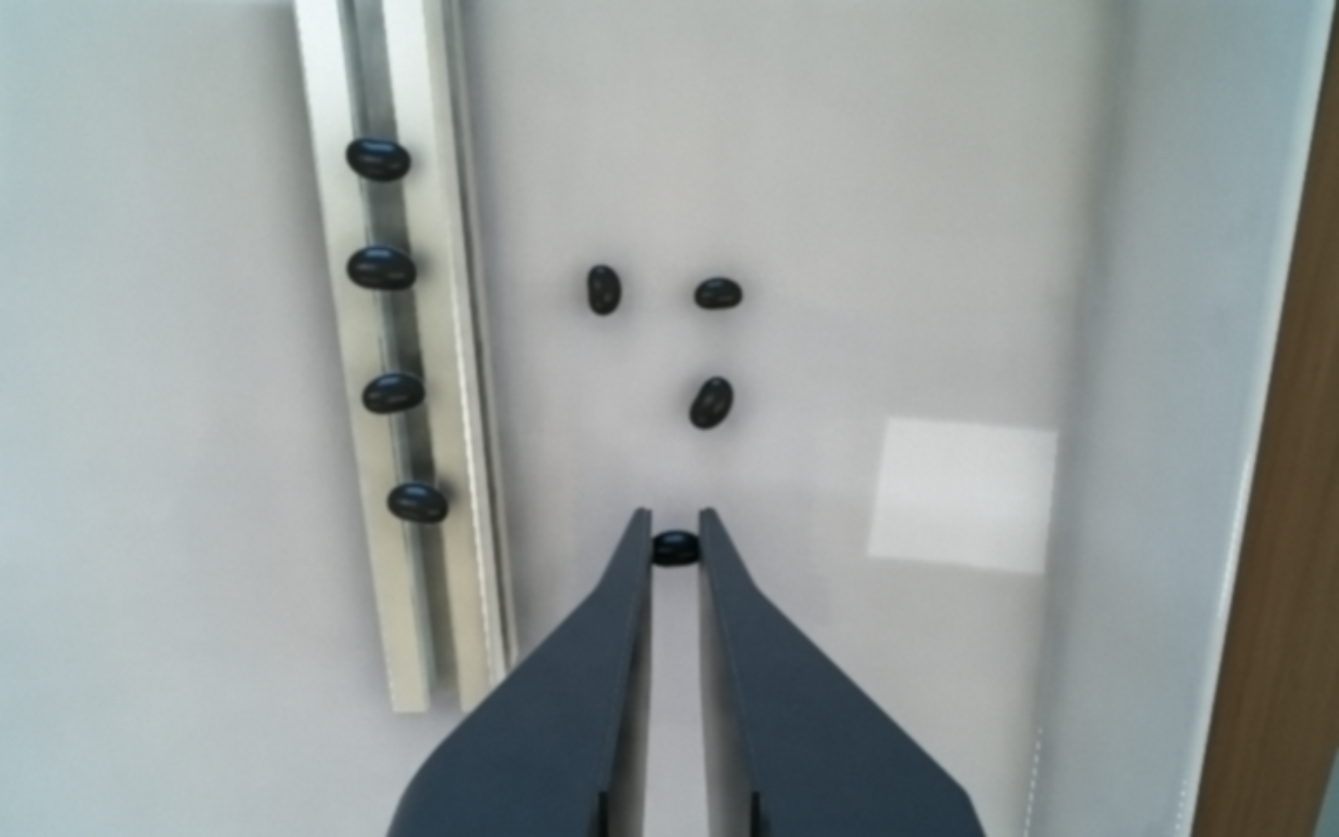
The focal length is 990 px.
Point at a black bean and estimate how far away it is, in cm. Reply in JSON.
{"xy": [368, 271], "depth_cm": 14.6}
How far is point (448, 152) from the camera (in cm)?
14.9
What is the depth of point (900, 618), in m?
0.19
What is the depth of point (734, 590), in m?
0.14
